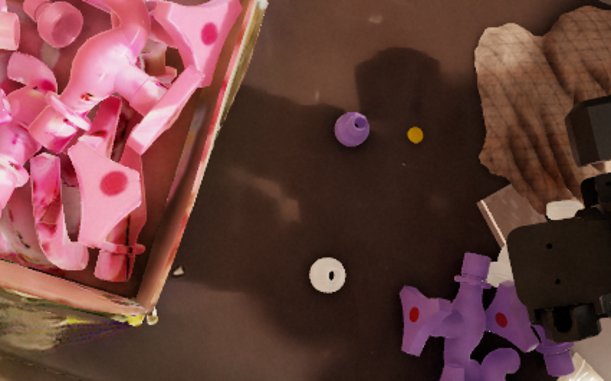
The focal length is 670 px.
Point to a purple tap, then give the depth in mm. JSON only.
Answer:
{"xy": [430, 321], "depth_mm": 453}

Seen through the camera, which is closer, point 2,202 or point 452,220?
point 2,202

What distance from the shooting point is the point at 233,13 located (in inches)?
13.33

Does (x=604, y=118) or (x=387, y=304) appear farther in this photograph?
(x=387, y=304)

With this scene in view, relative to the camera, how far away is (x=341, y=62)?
50.5cm

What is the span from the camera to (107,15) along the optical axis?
0.384 meters

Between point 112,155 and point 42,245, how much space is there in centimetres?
6.5

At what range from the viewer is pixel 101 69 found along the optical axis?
12.77 inches

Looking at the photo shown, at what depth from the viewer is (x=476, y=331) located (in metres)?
0.473

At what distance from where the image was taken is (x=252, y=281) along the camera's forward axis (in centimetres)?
47.7

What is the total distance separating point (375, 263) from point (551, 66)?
0.209m

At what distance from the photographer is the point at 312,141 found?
495 mm

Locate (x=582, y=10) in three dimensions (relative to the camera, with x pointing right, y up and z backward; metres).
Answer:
(0.222, 0.144, -0.540)

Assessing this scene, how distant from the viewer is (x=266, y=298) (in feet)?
1.565

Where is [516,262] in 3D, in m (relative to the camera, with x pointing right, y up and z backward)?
(0.123, -0.042, -0.395)

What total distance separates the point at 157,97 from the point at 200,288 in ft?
0.596

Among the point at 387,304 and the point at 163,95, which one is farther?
the point at 387,304

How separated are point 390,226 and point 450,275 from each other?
58 mm
